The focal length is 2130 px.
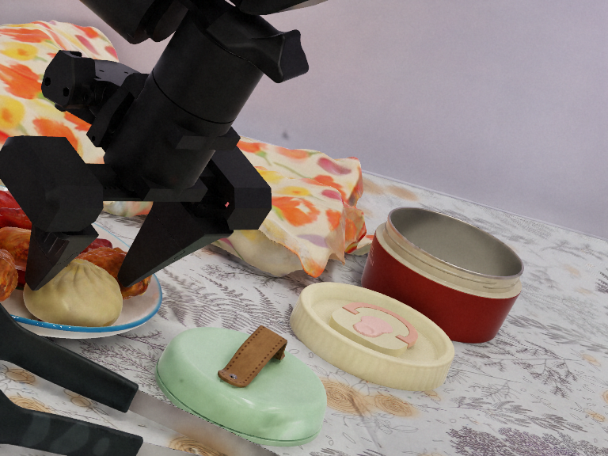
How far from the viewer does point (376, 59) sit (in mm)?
1869

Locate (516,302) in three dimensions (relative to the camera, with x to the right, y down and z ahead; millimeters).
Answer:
(170, 59, 1703)

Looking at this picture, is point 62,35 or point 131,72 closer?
point 131,72

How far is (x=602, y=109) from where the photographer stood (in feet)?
6.335

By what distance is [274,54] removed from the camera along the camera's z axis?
47.65 inches

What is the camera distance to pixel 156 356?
1361mm

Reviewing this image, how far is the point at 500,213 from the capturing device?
6.237 ft

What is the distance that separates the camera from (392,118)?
1.895m

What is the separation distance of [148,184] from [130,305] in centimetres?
15.9

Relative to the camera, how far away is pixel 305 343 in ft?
4.808

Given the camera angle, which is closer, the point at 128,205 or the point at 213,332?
the point at 213,332

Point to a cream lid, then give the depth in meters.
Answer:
(347, 325), 1.475 meters

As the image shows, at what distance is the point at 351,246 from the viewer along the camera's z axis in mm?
1652

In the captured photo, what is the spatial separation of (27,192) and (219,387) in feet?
0.580

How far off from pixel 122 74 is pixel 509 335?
0.457 metres

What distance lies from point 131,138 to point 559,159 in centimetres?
76.7

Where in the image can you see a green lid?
(275,410)

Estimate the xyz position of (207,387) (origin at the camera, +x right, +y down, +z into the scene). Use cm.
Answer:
(-5.9, 9.7, 129.6)

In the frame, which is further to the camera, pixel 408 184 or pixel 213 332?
pixel 408 184
